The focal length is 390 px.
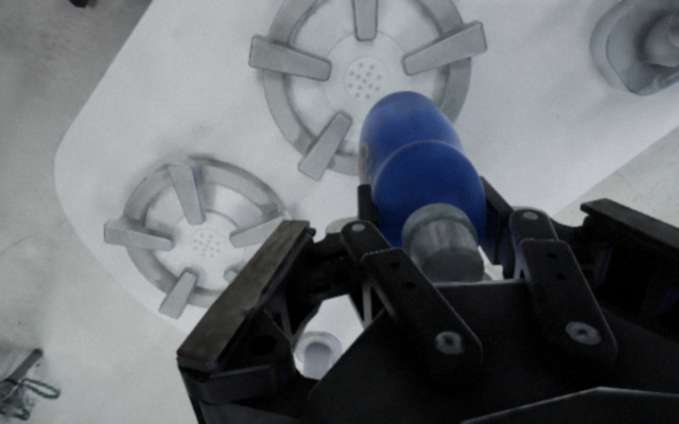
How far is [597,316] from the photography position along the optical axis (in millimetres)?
79

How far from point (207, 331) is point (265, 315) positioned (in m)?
0.01

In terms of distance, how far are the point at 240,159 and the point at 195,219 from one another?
53mm

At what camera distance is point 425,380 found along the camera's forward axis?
0.07 meters

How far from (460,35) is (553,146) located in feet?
0.37

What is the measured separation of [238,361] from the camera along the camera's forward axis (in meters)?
0.08

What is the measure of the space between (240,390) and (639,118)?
1.014 feet

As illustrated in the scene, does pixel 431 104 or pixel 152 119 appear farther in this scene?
pixel 152 119

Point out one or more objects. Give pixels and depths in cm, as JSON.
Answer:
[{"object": "blue detergent bottle", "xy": [429, 159], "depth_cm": 14.0}]

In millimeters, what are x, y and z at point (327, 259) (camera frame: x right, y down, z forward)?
(-4, 15, 123)

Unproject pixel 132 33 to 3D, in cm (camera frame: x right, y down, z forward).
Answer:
(-13.0, -11.2, 24.6)

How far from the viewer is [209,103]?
26.5 centimetres

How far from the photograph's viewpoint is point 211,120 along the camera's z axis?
27.0 centimetres

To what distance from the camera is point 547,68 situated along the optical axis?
0.830 feet

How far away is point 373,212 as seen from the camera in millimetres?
142

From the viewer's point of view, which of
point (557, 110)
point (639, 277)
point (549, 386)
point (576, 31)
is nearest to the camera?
point (549, 386)

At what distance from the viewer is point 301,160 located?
25.9cm
